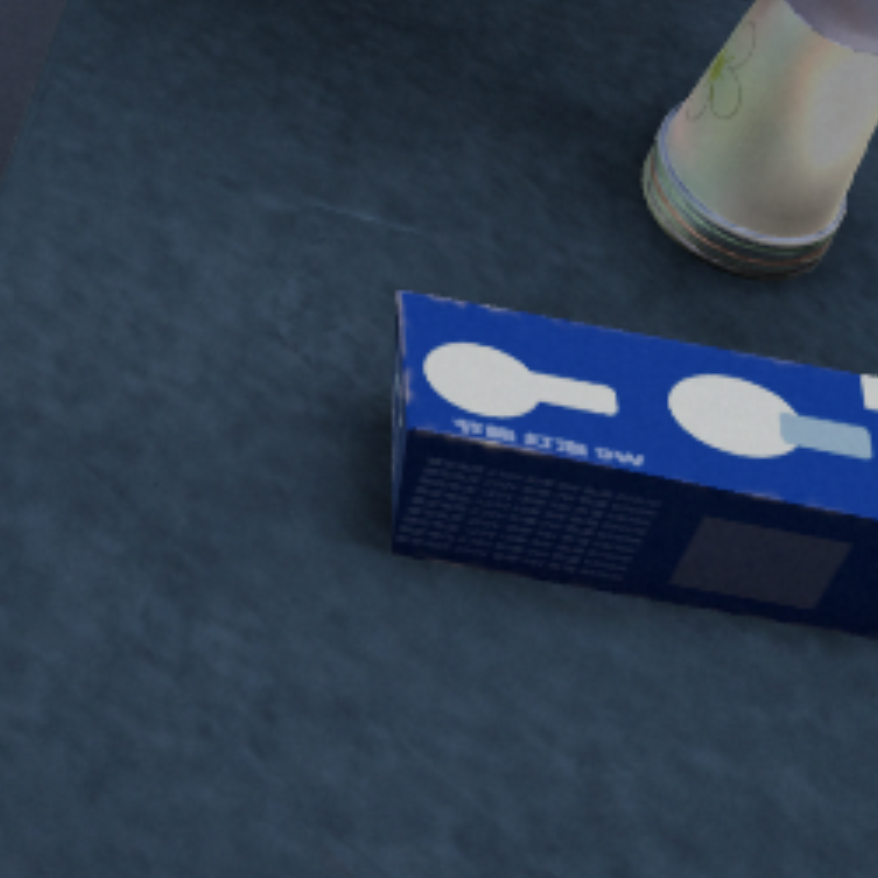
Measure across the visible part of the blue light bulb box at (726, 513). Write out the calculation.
Actual span ≈ 8.2 cm
Edge pixels: (714, 612), (746, 353)
Span in the image = √((746 − 714)² + (612 − 353)²) = 261 px
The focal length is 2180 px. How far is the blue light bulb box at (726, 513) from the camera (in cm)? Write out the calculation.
Distance from the camera = focal length × actual span ÷ span in the image = 2180 × 8.2 ÷ 261 = 68.5 cm
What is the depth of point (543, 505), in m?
0.64
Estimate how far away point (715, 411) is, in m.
0.67
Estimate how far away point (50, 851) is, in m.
0.54
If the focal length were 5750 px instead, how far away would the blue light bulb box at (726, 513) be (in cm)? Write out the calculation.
Distance from the camera = focal length × actual span ÷ span in the image = 5750 × 8.2 ÷ 261 = 180.7 cm
